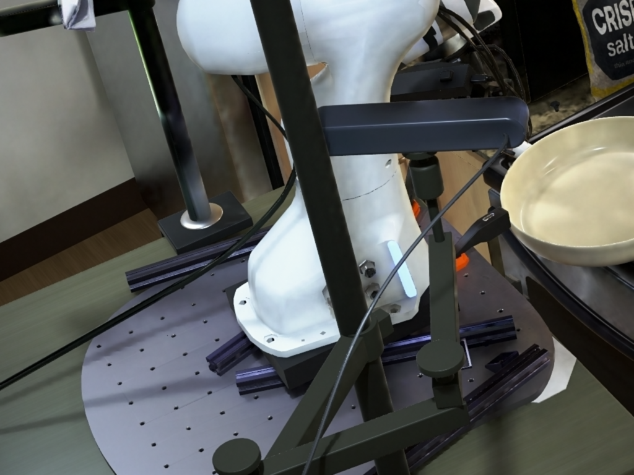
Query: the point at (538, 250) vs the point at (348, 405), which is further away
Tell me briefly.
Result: It would be the point at (538, 250).
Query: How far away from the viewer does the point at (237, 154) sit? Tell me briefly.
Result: 326 cm.
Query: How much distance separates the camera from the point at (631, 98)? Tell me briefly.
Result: Depth: 249 cm.
